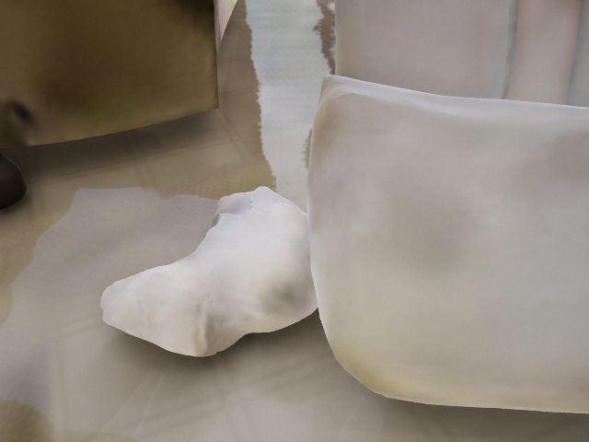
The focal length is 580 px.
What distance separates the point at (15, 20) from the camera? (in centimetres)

18.9

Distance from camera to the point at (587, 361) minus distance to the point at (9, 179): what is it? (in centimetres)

-11.0

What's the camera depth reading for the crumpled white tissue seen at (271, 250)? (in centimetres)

14.4

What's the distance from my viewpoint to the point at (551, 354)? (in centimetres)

9.7

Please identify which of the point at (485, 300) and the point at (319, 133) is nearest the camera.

point at (485, 300)

